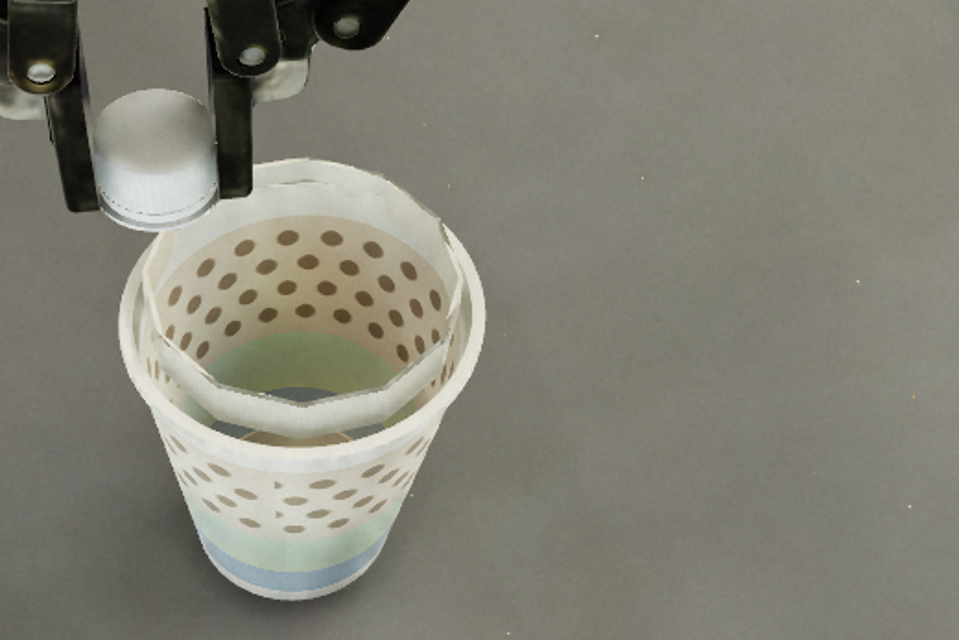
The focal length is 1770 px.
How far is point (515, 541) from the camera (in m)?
0.530
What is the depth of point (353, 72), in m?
0.651
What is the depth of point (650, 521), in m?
0.540
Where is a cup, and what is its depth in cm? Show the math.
Position in the image: (294, 310)
Endpoints: (195, 528), (378, 173)
Size in the image = √((378 - 195)² + (528 - 173)²) = 399 px
True size ≈ 10.8 cm
Distance = focal length × true size / size in the image = 1770 × 10.8 / 399 = 47.9 cm
